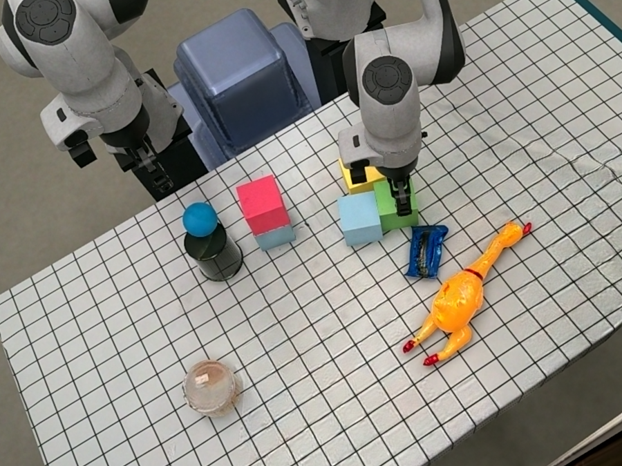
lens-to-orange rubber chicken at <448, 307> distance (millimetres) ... 1110
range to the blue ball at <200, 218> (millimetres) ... 1165
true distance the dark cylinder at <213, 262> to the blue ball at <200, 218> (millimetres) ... 93
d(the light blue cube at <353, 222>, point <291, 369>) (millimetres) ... 285
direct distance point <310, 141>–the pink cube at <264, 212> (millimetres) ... 268
